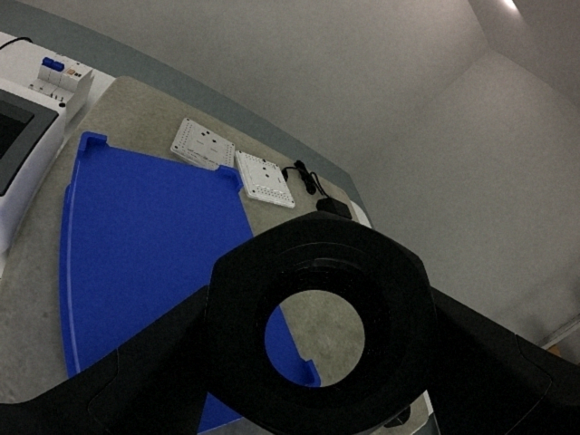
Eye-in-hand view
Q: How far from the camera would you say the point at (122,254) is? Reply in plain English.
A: 12.5 cm or so.
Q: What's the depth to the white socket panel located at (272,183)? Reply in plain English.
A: 38.3 cm from the camera.
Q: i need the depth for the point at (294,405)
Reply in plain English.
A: 4.5 cm or so.
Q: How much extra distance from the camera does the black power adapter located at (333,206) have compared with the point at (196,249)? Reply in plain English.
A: Depth difference is 26.2 cm.
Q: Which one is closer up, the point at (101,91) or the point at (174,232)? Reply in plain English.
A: Pretty sure it's the point at (174,232).
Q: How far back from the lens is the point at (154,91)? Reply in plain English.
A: About 33.5 cm.
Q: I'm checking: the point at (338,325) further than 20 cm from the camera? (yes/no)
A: yes
